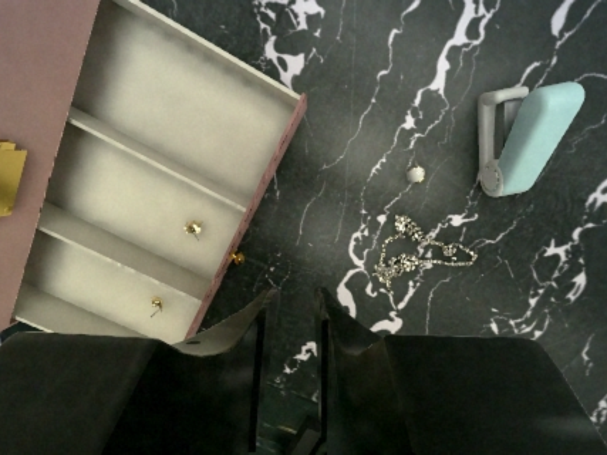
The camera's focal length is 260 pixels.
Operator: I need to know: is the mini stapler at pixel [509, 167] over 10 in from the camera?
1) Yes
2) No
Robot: 2
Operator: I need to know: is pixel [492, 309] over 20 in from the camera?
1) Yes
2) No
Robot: 2
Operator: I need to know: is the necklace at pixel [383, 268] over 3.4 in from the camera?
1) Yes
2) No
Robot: 1
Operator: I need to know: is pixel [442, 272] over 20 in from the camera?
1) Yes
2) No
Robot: 2
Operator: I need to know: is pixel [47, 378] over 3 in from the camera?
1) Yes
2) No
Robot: 2
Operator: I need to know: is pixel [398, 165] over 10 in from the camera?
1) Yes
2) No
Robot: 2
